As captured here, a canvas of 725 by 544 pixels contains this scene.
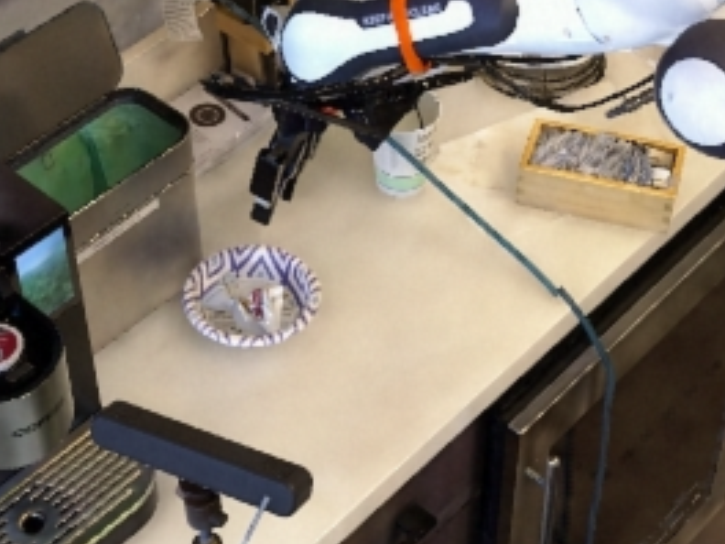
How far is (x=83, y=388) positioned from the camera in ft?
5.474

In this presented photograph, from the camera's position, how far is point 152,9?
2.026m

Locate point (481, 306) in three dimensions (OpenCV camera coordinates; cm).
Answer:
(13.2, 3.8, 186.8)

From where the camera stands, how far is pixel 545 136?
77.83 inches

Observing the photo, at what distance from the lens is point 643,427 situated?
214.3cm

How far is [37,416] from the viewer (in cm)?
142.2

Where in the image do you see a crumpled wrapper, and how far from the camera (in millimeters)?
(265, 320), 1817 millimeters

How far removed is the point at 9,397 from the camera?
139.4 centimetres

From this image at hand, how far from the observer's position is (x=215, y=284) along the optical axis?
6.145 feet

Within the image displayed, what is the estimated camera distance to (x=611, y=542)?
7.488 feet

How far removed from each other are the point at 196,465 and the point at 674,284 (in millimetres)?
915

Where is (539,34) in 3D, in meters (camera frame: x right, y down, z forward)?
(0.145, -0.195, 1.378)
